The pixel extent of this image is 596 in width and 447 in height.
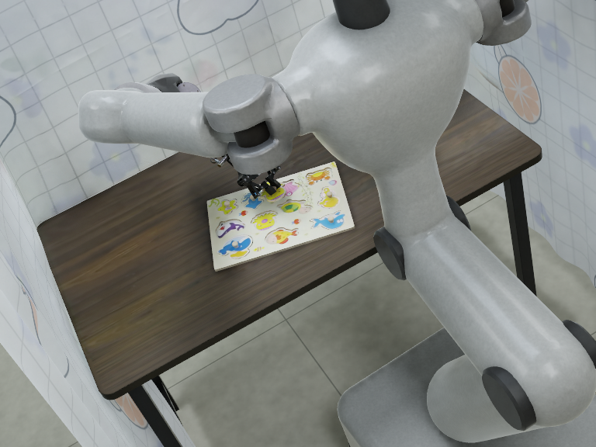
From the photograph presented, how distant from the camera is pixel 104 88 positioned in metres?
2.001

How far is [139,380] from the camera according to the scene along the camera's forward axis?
166.8cm

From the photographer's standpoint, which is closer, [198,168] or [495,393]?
[495,393]

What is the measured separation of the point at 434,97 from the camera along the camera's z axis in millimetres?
1344

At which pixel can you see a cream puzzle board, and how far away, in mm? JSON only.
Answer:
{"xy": [277, 226], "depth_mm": 1857}

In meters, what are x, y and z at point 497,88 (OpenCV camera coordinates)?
(0.511, -0.346, 2.288)

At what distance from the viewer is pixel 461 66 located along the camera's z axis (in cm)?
135.0

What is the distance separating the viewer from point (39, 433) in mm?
2617

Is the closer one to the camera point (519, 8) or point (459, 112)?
point (519, 8)

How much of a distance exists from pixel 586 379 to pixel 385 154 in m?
0.461

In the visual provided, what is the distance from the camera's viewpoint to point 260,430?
2.419 m

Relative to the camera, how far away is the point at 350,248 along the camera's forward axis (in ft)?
5.787

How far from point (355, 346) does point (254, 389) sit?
309 mm

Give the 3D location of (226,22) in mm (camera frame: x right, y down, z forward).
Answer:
(-165, -462, 2046)

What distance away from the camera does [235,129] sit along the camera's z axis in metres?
1.298

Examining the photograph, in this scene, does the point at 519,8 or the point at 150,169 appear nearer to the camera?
the point at 519,8

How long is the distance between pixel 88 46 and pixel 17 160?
0.298 meters

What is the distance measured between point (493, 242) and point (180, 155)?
3.446 feet
